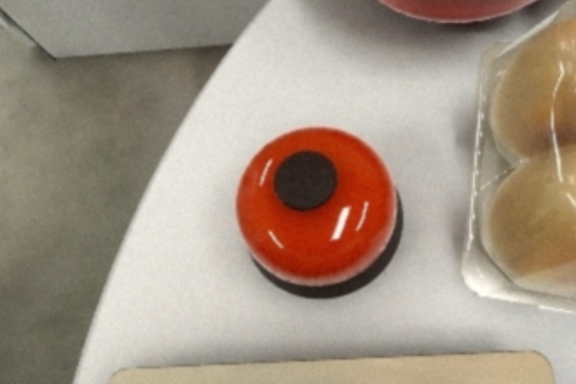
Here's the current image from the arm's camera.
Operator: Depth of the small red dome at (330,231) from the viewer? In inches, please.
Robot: around 5.5 inches
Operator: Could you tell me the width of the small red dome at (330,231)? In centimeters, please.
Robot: around 6.1 centimeters
